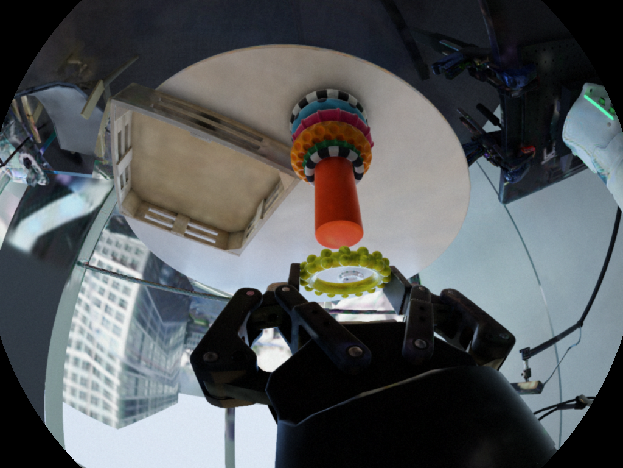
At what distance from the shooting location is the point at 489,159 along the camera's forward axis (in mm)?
396

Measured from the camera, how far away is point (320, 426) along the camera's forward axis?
35mm

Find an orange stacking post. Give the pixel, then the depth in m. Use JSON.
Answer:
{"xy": [345, 212], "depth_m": 0.168}

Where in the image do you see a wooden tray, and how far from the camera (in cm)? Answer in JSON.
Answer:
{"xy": [244, 162], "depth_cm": 34.1}

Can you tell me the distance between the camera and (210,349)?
6.8cm

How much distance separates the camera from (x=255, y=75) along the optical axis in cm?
22.9

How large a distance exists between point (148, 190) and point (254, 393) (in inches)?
18.64

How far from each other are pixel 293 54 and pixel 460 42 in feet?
2.244

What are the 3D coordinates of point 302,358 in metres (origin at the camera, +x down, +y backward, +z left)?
(0.045, -0.073, 0.003)

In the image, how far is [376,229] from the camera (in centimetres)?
49.8

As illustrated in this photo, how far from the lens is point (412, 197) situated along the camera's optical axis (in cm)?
40.7

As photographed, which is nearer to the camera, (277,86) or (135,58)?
(277,86)

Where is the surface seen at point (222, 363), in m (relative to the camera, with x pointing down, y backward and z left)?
(0.043, -0.063, 0.030)

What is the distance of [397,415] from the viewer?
1.17 inches

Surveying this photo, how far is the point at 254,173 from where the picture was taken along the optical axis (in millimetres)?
363

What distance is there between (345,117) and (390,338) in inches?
8.18

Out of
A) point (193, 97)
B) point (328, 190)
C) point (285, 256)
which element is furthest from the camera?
point (285, 256)

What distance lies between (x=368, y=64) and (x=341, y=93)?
0.176ft

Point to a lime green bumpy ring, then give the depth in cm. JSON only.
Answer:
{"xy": [366, 261], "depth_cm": 13.0}

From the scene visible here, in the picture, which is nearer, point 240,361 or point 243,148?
point 240,361

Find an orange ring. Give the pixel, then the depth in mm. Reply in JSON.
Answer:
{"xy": [355, 136], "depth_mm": 204}
